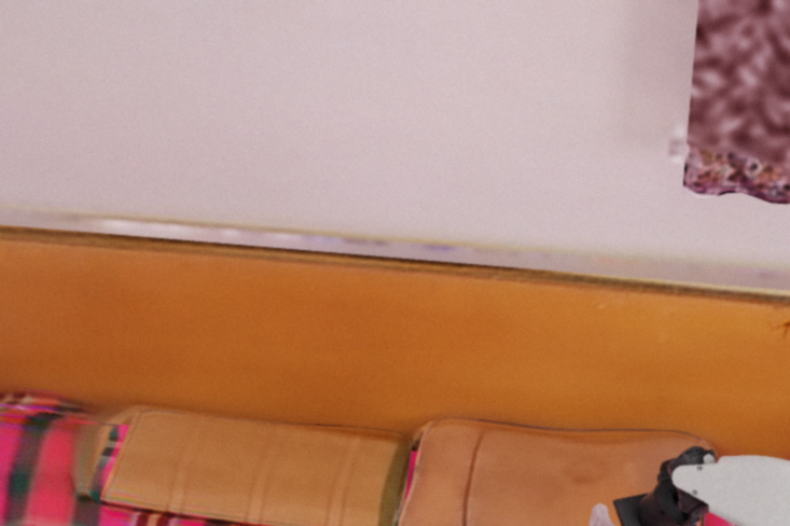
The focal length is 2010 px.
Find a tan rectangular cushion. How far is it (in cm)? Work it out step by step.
Location: (265, 486)
Opposite edges: (117, 454), (406, 489)
Apparent span = sqrt((406 - 117)^2 + (489 - 454)^2) = 291 px
Real span: about 43.0 cm
Distance = focal length * real span / apparent span = 2010 * 43.0 / 291 = 297.0 cm
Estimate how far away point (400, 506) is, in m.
2.935
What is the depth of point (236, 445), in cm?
297.7
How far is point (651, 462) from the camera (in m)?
2.925
